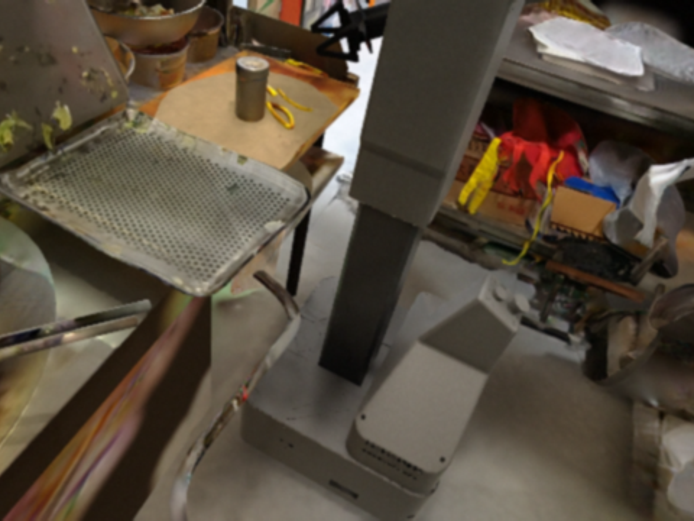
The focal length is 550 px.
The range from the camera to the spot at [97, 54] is 36 inches.
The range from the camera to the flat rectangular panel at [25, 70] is 31 inches.
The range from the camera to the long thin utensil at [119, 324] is 21 inches.
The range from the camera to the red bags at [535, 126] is 73 inches.
